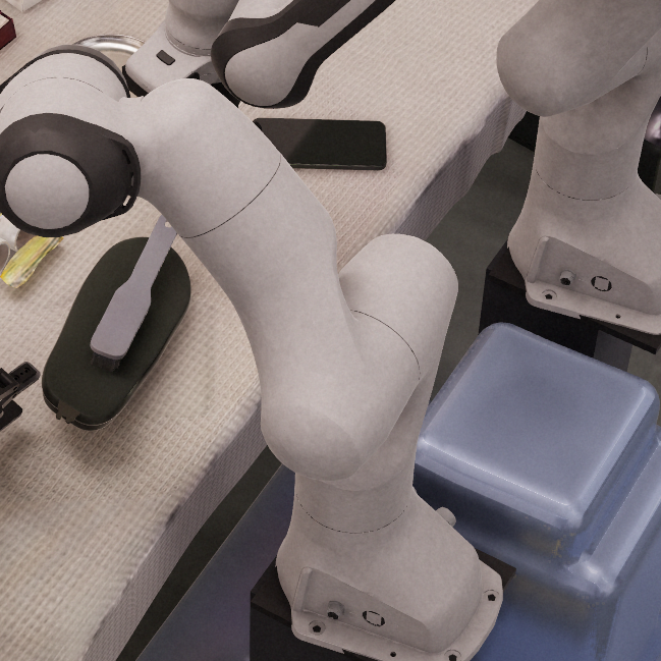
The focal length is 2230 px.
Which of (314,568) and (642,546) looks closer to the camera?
(314,568)

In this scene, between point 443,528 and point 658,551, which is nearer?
point 443,528

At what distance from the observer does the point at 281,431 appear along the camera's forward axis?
187.2 cm

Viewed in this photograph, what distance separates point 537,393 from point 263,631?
37.8 centimetres

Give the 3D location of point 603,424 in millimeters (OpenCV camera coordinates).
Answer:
(280, 96, 2301)

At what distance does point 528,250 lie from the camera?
243.3cm

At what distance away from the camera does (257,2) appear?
209.1 centimetres

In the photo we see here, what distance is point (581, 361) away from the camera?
7.728 feet

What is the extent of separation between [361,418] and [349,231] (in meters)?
0.66

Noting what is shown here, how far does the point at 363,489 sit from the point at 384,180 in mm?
628

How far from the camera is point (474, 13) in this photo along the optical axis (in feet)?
9.01

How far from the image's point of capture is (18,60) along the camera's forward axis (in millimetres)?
2669

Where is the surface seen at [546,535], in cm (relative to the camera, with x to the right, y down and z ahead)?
(21.7, 20.5, 225.0)

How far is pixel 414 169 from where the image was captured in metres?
2.57

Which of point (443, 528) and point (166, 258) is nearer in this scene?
point (443, 528)

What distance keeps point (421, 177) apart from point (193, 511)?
0.51 metres

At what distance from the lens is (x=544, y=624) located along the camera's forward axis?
2.35m
